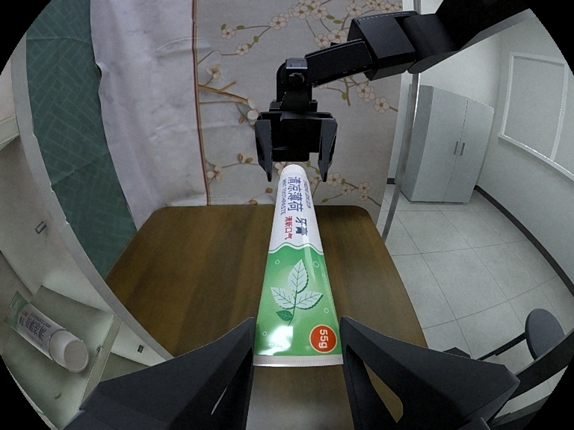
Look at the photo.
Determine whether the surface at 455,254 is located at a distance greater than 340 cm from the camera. No
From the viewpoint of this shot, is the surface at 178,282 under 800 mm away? Yes
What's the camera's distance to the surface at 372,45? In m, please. 0.254 m
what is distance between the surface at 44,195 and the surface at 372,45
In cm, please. 41.3 cm
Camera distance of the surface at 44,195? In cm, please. 6.6 cm
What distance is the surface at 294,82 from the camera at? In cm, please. 22.4 cm
